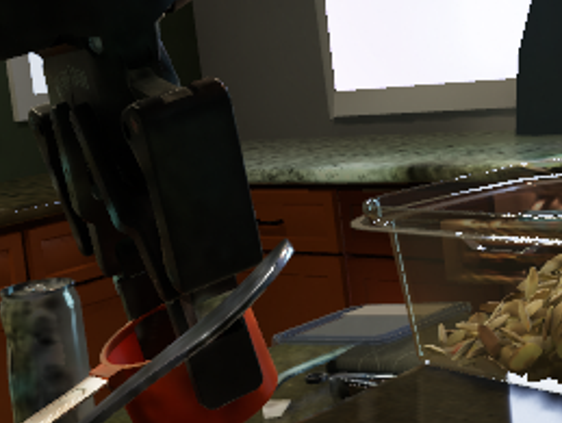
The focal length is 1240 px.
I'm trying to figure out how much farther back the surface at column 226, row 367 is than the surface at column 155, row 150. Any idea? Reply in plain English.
Around 0.053 m, I think.
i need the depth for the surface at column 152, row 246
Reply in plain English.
Depth: 0.385 m.
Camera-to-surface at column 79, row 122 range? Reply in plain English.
0.389 m or so.
